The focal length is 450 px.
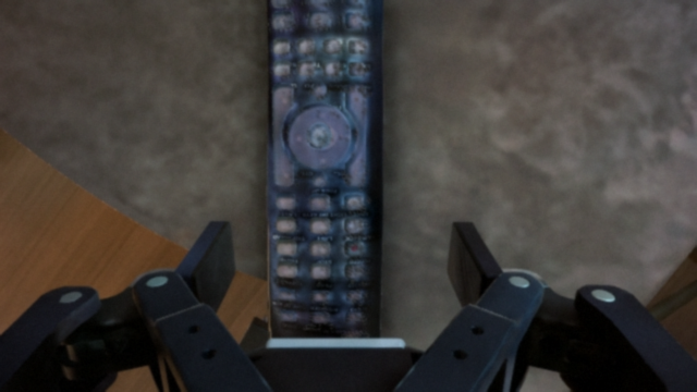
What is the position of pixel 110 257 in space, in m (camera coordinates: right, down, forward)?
(-0.404, 0.105, 0.756)

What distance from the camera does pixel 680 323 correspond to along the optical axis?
793mm

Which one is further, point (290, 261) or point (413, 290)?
point (413, 290)

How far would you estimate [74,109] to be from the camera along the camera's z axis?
0.20 m

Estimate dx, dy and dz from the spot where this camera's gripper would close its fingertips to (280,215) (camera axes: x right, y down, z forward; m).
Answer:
(-0.026, -0.006, 0.015)

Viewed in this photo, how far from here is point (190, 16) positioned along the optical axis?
0.638 ft

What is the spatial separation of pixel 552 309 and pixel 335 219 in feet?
0.30

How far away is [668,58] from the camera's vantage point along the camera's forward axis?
0.20m

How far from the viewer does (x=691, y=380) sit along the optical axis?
8.3 centimetres

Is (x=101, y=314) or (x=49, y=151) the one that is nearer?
(x=101, y=314)

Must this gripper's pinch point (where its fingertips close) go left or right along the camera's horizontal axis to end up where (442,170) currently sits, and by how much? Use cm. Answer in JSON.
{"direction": "right", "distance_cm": 4.6}

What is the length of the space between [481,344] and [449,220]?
12.3 centimetres

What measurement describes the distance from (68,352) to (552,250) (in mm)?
192

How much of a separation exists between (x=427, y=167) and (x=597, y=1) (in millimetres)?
105

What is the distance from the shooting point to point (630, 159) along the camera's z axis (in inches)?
8.07

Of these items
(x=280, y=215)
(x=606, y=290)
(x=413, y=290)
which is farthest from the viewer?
(x=413, y=290)

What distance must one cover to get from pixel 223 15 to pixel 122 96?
0.06m

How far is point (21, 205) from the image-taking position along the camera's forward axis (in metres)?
0.74

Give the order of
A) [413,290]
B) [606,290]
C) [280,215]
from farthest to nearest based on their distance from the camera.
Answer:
[413,290] > [280,215] > [606,290]

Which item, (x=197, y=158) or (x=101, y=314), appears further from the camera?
(x=197, y=158)

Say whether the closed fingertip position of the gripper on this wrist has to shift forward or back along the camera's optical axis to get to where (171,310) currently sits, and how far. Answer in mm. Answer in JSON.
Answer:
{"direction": "back", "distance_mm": 68}

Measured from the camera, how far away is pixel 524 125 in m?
0.20

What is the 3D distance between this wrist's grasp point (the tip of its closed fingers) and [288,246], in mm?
27

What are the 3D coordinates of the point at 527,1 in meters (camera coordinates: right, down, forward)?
(0.079, -0.086, 0.197)

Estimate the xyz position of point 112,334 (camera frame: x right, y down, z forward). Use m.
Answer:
(-0.058, 0.034, 0.109)

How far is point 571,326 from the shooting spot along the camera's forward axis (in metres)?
0.11

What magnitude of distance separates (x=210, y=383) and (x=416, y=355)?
0.04 meters
